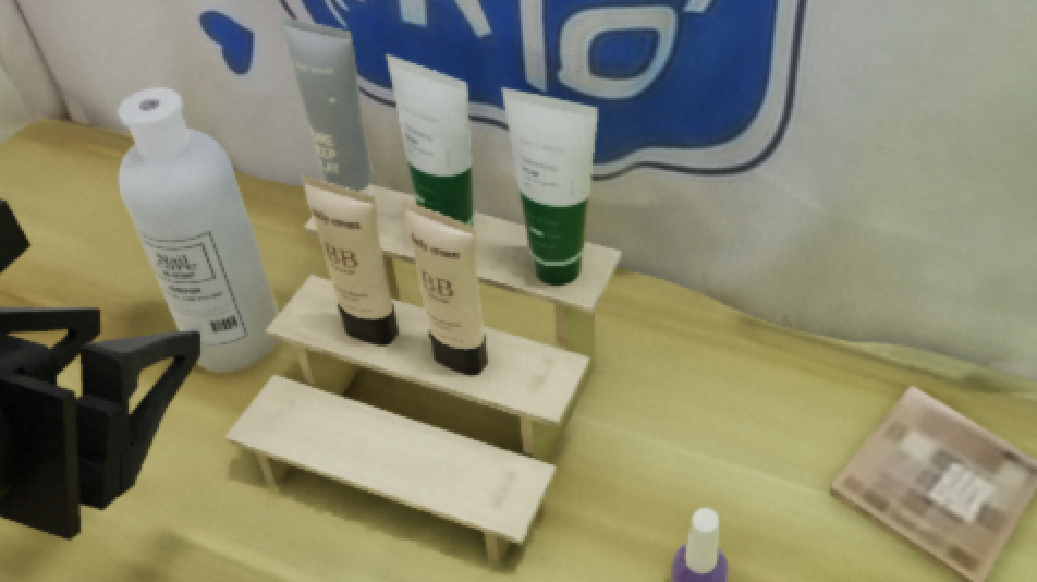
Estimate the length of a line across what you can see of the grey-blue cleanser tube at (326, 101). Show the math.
Actual size ~ 3.3 cm
Endpoints: (303, 107), (359, 93)
Size in pixels = sqrt((359 - 303)**2 + (107 - 93)**2) = 58 px
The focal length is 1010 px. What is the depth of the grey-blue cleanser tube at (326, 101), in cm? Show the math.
Depth = focal length * actual size / size in pixels = 1010 * 3.3 / 58 = 57.5 cm
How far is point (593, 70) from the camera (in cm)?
62.0
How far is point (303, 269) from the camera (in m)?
0.763
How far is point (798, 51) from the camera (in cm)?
59.2
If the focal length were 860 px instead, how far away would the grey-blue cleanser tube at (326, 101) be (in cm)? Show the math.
Depth = focal length * actual size / size in pixels = 860 * 3.3 / 58 = 48.9 cm
